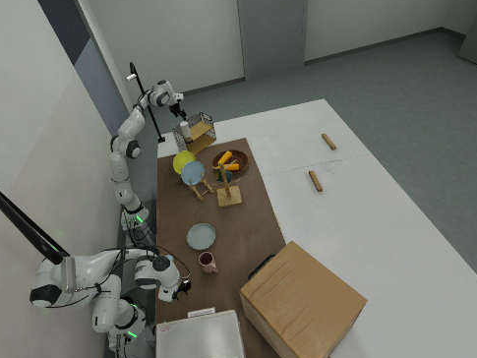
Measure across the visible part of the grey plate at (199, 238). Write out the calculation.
Physical span ≈ 18.5 cm
Opposite edges: (186, 236), (215, 236)
Apparent span = 215 − 186 = 29 px
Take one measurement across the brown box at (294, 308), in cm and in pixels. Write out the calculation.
Physical span ≈ 41.5 cm
Opposite edges: (268, 342), (327, 267)
Apparent span = √((327 − 268)² + (342 − 267)²) = 95 px
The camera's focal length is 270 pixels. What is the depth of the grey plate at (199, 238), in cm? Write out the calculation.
Distance from the camera = focal length × physical span / apparent span = 270 × 18.5 / 29 = 172.2 cm
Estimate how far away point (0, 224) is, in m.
1.331
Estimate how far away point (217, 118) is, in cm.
395.3
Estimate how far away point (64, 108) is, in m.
2.243
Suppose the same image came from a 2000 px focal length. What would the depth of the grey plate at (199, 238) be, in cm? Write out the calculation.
Distance from the camera = focal length × physical span / apparent span = 2000 × 18.5 / 29 = 1275.9 cm
